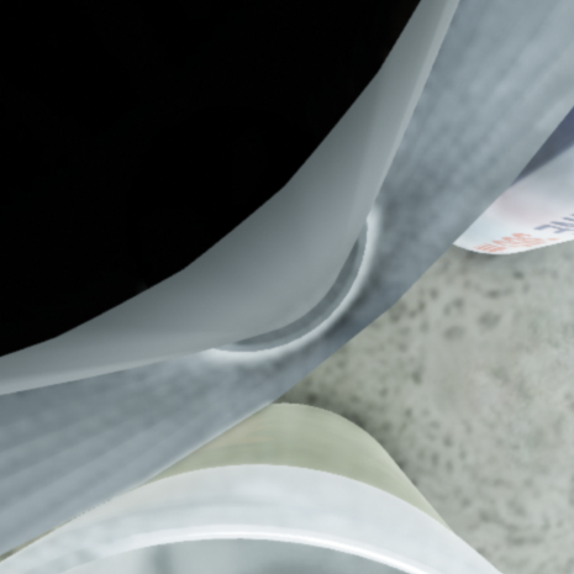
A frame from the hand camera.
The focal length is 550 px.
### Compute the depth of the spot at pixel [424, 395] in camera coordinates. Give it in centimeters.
Its depth is about 16.2 centimeters.

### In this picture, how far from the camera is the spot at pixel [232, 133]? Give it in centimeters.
It's 16.1 centimeters away.

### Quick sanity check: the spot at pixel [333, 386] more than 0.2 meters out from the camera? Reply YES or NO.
NO

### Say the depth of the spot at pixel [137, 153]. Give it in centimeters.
The spot at pixel [137, 153] sits about 15.6 centimeters away.

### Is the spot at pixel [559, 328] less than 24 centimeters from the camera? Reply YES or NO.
YES

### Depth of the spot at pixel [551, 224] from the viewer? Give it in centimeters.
It's roughly 10.5 centimeters from the lens.

